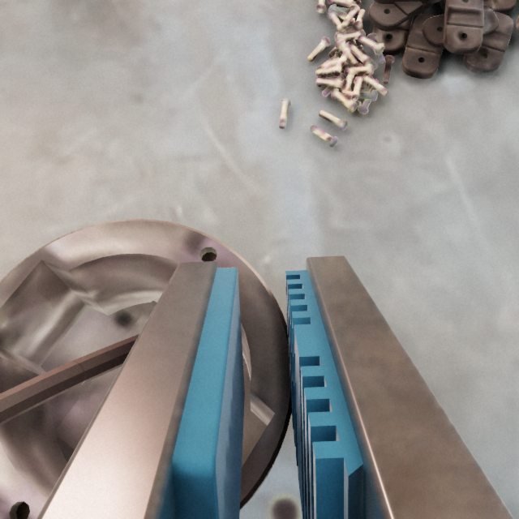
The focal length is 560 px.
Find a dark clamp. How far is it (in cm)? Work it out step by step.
Position in the image: (422, 58)
Endpoints: (407, 41), (442, 51)
Apparent size = √((442 − 407)² + (51 − 41)²) = 36 px
Physical size ≈ 1.1 cm
Depth = focal length × physical size ÷ apparent size = 560 × 1.1 ÷ 36 = 17.1 cm
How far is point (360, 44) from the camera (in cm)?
17.8
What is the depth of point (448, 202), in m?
0.16
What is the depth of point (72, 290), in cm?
10.1
